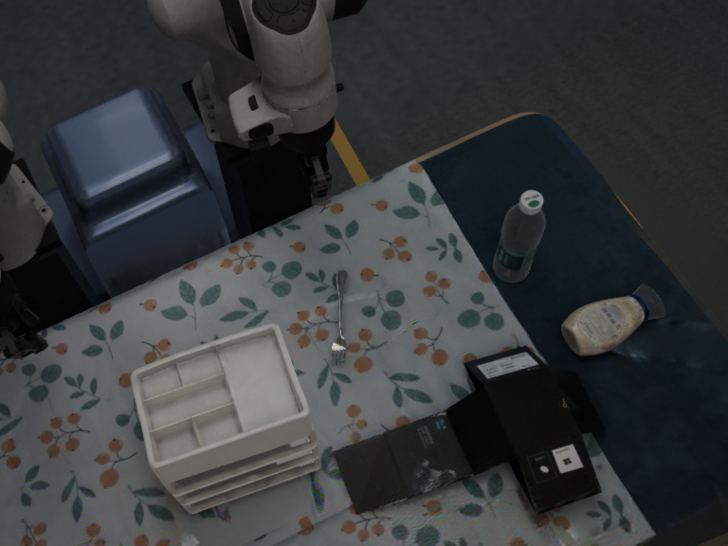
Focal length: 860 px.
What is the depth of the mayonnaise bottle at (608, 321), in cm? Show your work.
Physical size ~ 15.6 cm
Edge pixels: (566, 342), (659, 296)
Apparent size = sqrt((659 - 566)**2 + (342 - 296)**2) = 104 px
Distance = focal length * physical size / apparent size = 860 * 15.6 / 104 = 129.0 cm
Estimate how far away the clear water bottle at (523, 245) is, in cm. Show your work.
Physical size ~ 5.6 cm
Edge pixels: (500, 238), (536, 249)
Apparent size = sqrt((536 - 500)**2 + (249 - 238)**2) = 38 px
Distance = focal length * physical size / apparent size = 860 * 5.6 / 38 = 126.7 cm
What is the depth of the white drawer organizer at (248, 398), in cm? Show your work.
Physical size ~ 21.4 cm
Edge pixels: (146, 447), (303, 391)
Apparent size = sqrt((303 - 146)**2 + (447 - 391)**2) = 167 px
Distance = focal length * physical size / apparent size = 860 * 21.4 / 167 = 110.2 cm
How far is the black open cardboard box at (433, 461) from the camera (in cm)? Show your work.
Physical size ~ 38.3 cm
Edge pixels: (347, 491), (593, 406)
Apparent size = sqrt((593 - 347)**2 + (491 - 406)**2) = 260 px
Distance = focal length * physical size / apparent size = 860 * 38.3 / 260 = 126.7 cm
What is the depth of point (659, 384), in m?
1.315
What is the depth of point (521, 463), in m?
1.201
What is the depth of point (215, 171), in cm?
210.3
